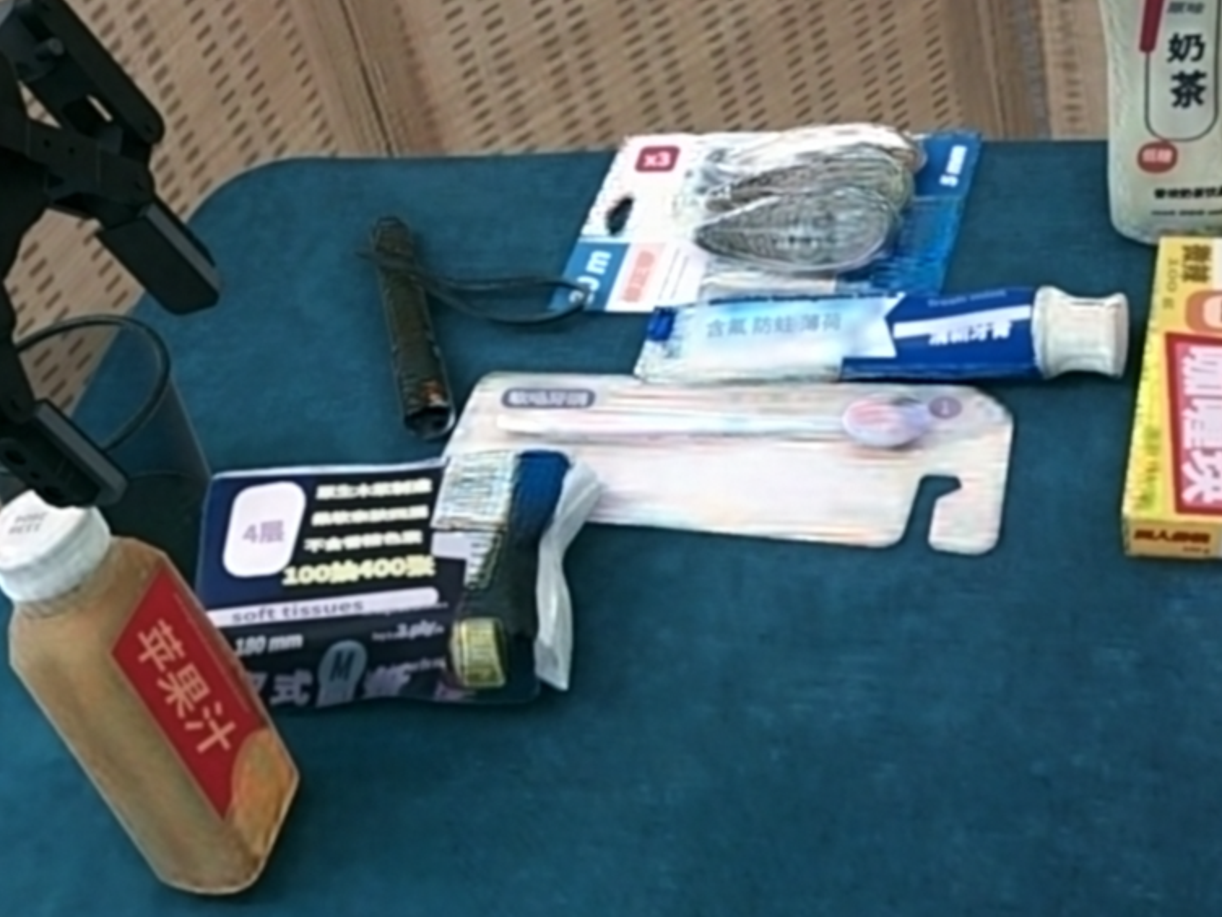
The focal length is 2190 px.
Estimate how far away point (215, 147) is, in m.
1.315
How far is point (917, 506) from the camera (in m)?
0.850
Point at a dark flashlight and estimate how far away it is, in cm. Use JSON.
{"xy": [428, 399], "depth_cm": 93.4}
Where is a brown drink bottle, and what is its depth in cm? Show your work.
Location: (174, 756)
Opposite edges: (86, 772), (241, 665)
Size in pixels = sqrt((241 - 86)^2 + (772 - 665)^2) = 188 px
Actual size ≈ 6.6 cm
Depth = focal length * actual size / size in pixels = 2190 * 6.6 / 188 = 76.9 cm
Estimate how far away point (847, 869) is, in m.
0.741
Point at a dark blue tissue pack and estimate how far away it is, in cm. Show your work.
Location: (337, 628)
Opposite edges: (195, 586), (562, 574)
Size in pixels = sqrt((562 - 195)^2 + (586 - 574)^2) = 367 px
Actual size ≈ 14.5 cm
Depth = focal length * actual size / size in pixels = 2190 * 14.5 / 367 = 86.5 cm
